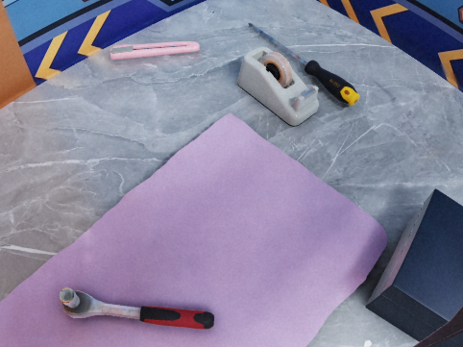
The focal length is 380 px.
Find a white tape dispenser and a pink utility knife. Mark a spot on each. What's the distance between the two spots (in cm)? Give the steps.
White tape dispenser: at (296, 108), depth ≈ 48.4 cm
Pink utility knife: at (157, 48), depth ≈ 57.8 cm
Offset across the image ≈ 22.9 cm
Depth offset = 57.8 − 48.4 = 9.4 cm
Straight-line distance = √(offset across the image² + depth offset²) = √(22.9² + 9.4²) = 24.8 cm
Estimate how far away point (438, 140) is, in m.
0.50
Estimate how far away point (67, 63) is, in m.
0.59
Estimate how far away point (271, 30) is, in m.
0.63
